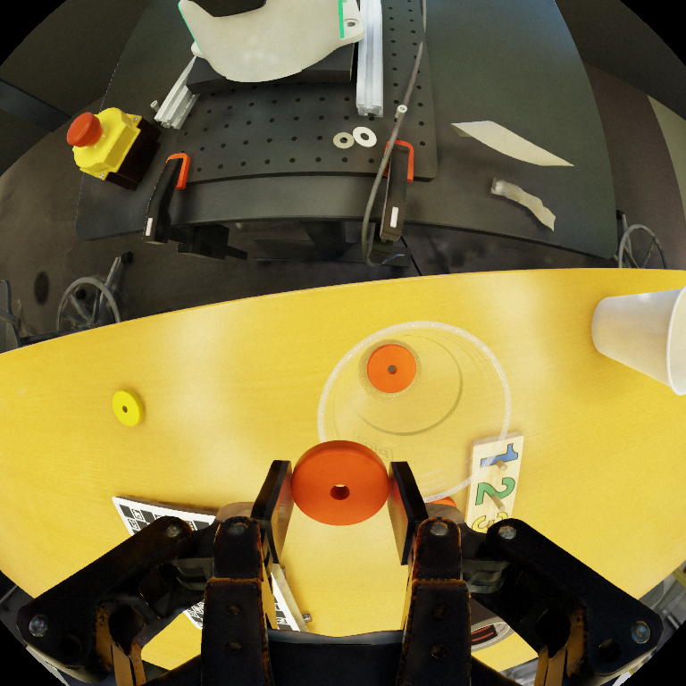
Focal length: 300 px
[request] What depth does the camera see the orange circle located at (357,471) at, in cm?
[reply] 10.3 centimeters
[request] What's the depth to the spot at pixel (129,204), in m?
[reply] 0.271 meters
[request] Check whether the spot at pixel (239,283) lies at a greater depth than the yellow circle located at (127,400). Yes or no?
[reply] Yes
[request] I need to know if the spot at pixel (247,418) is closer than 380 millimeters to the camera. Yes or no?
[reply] Yes
